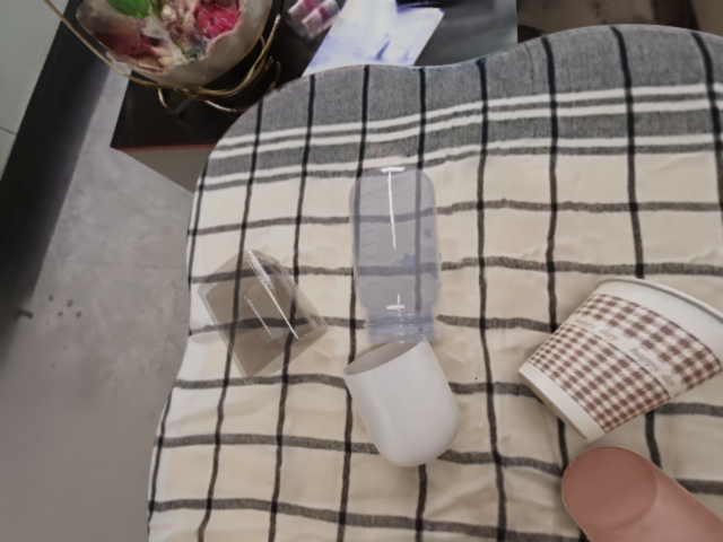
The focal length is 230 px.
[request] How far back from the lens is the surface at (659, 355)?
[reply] 5.0 in.
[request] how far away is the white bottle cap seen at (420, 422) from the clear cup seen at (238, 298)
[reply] 5.7 in.
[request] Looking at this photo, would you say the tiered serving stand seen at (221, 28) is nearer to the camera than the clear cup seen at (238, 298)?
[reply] No.
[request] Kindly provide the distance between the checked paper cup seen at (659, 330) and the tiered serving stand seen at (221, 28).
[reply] 21.1 in.
